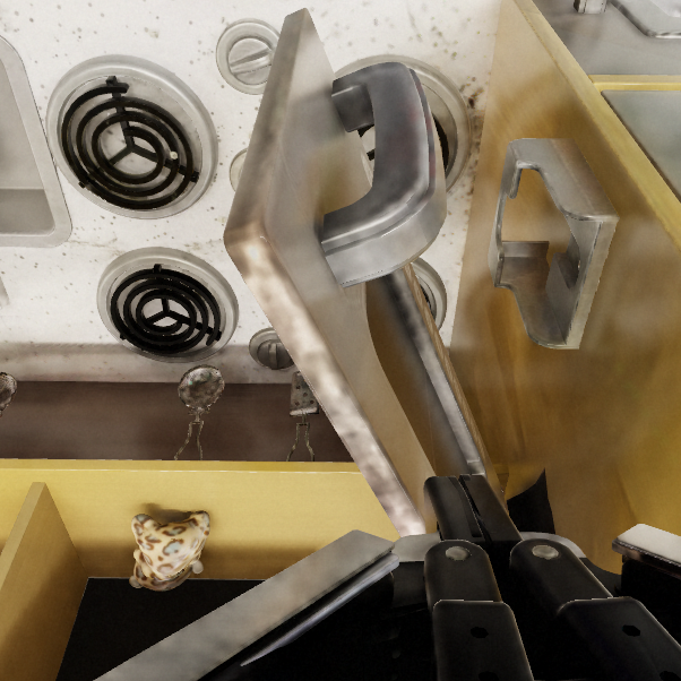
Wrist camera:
[INFO] the hanging utensil at 194,388 depth beyond the door at 360,309: 44.3 cm
[INFO] the stuffed toy at 165,563 depth from viewpoint: 42.9 cm
[INFO] the point at 136,151 depth (from camera): 53.8 cm
[INFO] sensor-to-point at 355,509 distance: 45.8 cm
